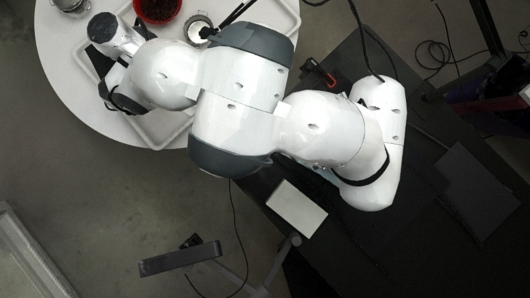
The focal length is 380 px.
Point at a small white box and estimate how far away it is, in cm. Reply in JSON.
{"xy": [291, 204], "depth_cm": 103.8}
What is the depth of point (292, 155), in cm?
50.5
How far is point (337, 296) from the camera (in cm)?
182.0
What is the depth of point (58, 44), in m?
1.290
